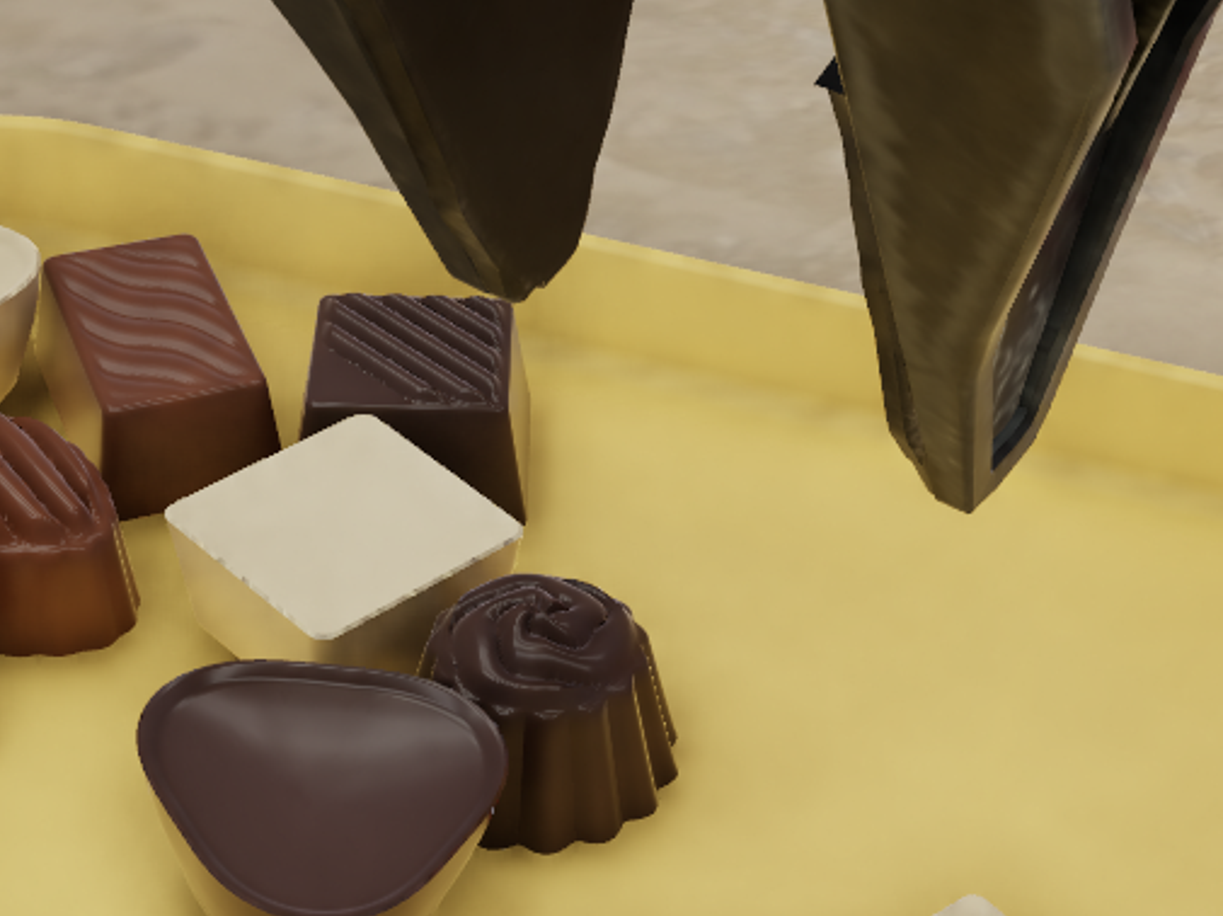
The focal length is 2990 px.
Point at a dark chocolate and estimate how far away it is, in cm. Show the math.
Location: (250, 752)
Endpoints: (155, 811), (476, 843)
Size in the image = √((476 − 155)² + (843 − 811)²) = 323 px
Actual size ≈ 2.9 cm
Distance from the camera = focal length × actual size / size in the image = 2990 × 2.9 / 323 = 26.8 cm
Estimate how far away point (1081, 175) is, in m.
0.23
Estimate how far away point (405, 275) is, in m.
0.36
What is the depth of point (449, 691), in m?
0.29
